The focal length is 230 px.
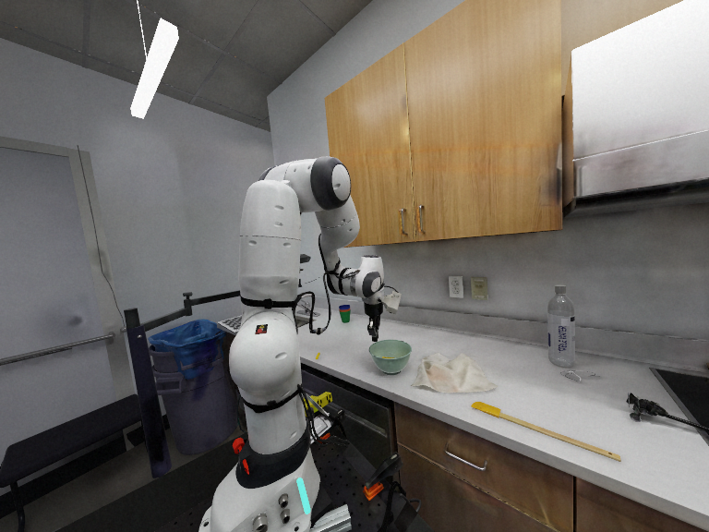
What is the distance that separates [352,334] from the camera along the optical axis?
4.266ft

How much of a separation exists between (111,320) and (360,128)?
2.133 m

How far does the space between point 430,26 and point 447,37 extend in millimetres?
87

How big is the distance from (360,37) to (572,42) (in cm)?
122.6

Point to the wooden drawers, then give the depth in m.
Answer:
(529, 484), 0.569 m

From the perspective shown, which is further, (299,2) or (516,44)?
(299,2)

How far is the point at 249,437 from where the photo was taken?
16.79 inches

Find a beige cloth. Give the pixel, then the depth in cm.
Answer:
(434, 369), 84.2 cm

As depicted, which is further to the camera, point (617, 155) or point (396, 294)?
point (396, 294)

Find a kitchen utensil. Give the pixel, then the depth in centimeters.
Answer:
[487,409], 64.9 centimeters

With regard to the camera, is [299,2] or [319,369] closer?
[319,369]

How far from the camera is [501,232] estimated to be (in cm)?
76.1

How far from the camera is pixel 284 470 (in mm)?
416

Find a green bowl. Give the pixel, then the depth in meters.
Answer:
(383, 348), 0.974 meters

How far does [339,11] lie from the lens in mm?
1347

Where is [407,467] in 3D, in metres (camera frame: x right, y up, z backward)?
(0.185, -0.701, -0.798)

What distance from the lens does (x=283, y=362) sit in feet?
1.125

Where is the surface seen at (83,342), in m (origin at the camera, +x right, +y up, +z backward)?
(-1.760, -0.495, -1.490)

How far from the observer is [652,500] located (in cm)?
42.6

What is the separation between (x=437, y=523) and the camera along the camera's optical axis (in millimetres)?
751

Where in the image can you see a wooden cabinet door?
(461, 104)

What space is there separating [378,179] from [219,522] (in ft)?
3.571

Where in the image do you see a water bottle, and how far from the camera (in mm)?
[558,345], 823 mm
